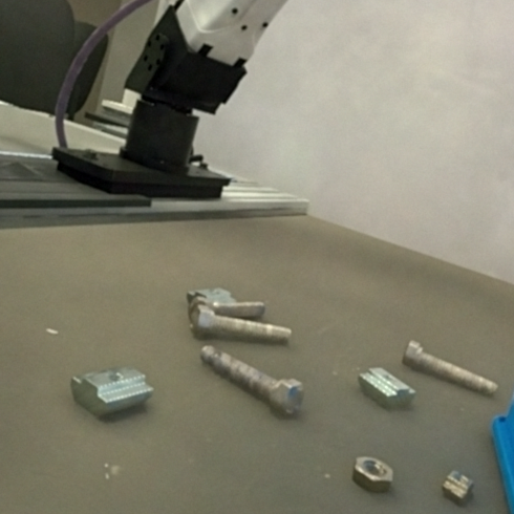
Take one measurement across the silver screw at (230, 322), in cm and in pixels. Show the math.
Real size: about 4.4 cm
Edge pixels: (191, 319), (279, 326)
Apparent size = sqrt((279 - 191)^2 + (326 - 319)^2) = 88 px
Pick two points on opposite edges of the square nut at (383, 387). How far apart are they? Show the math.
Real size: about 2.4 cm
Edge pixels: (363, 373), (408, 404)
Apparent size = sqrt((408 - 363)^2 + (404 - 373)^2) = 55 px
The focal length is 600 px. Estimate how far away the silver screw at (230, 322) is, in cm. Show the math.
Distance = focal length * real size / apparent size = 600 * 4.4 / 88 = 30.0 cm
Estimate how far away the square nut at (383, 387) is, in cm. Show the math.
Distance = focal length * real size / apparent size = 600 * 2.4 / 55 = 26.2 cm
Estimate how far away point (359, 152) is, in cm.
85.0
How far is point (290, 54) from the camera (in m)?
0.888
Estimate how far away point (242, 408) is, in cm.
22.3
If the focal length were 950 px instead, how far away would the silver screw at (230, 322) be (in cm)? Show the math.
Distance = focal length * real size / apparent size = 950 * 4.4 / 88 = 47.5 cm
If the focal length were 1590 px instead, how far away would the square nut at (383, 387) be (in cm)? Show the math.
Distance = focal length * real size / apparent size = 1590 * 2.4 / 55 = 69.4 cm
